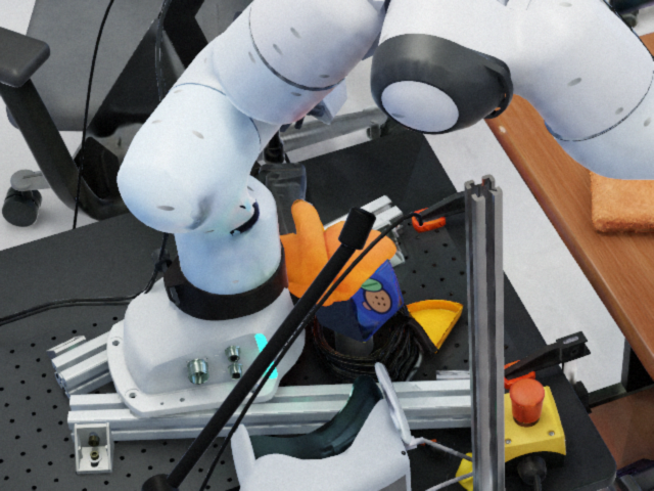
Input: distance the cube at pixel (366, 315) and the surface at (425, 382)
Reply in plain English.
Output: About 10 cm, straight-line.
Input: distance the surface at (59, 253) and the surface at (524, 86)
Reply in plain English.
Output: About 88 cm, straight-line.
Input: distance the surface at (462, 422) and the surface at (14, 117)
Reply in plain English.
Output: About 101 cm, straight-line.
Input: distance the surface at (41, 99) and the surface at (302, 342)
Reply in plain English.
Output: About 83 cm, straight-line.
Input: Give me the depth of the cube at pixel (366, 315). Reply in plain English.
Output: Roughly 201 cm.
